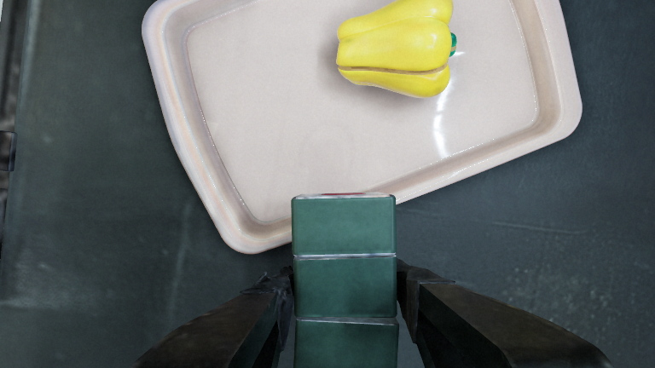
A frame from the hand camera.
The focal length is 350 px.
Question: Please tell me the depth of the dark green block at x=339, y=288 as seen from the camera. Report lengths in millimeters. Reply in plain English.
Answer: It's 123 mm away.

Question: Tell me the distance from the viewpoint to the yellow toy bell pepper at x=378, y=34. Report lengths in millimeters. Reply in plain English.
Answer: Around 166 mm.

Question: Which of the spot at x=420, y=316 and the spot at x=78, y=268 is at the front, depth-wise? Reply in plain English.
Answer: Should be the spot at x=420, y=316.

Question: Estimate the distance from the camera to the spot at x=56, y=37. Report lengths in millimeters. Reply in plain English.
Answer: The depth is 203 mm.

Question: Please tell me the depth of the spot at x=206, y=132 as seen from the camera. Report lengths in millimeters. Reply in plain English.
Answer: Its depth is about 205 mm.

Question: How far away from the viewer does the spot at x=43, y=13 sit in millimeters? Reply in plain English.
Answer: The camera is 203 mm from the spot at x=43, y=13.

Question: Estimate how far from the lens the spot at x=541, y=131 is. Report lengths in millimeters. Reply in plain English.
Answer: Around 201 mm.

